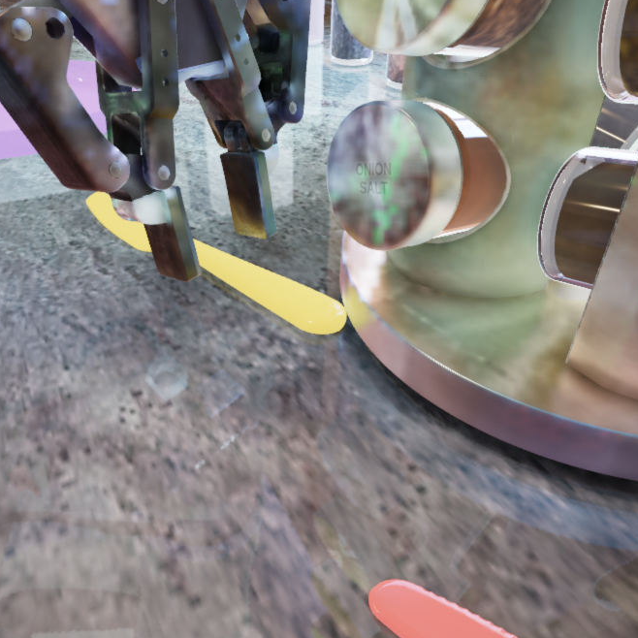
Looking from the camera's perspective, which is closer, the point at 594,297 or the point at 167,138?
the point at 594,297

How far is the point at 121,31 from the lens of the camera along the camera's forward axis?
0.596 feet

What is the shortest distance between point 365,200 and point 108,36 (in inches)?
3.86

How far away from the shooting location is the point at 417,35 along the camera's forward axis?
0.456 ft

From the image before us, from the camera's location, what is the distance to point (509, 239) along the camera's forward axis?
19.1cm

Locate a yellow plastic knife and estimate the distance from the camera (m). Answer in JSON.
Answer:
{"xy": [261, 281], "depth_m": 0.242}

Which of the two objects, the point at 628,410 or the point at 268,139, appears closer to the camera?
the point at 628,410

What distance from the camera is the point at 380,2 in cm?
14.4

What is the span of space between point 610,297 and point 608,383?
0.086 feet

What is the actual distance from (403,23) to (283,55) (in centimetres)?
11.2

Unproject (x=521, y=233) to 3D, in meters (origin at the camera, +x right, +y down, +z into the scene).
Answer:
(0.065, -0.028, 0.190)

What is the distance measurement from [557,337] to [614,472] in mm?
43

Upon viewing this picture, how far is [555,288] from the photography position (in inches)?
8.32

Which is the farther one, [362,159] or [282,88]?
[282,88]

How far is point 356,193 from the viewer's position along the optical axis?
181 millimetres

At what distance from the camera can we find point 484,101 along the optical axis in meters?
0.166

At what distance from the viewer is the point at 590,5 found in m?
0.150

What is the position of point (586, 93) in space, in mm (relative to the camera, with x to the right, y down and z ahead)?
(75, -64, 166)
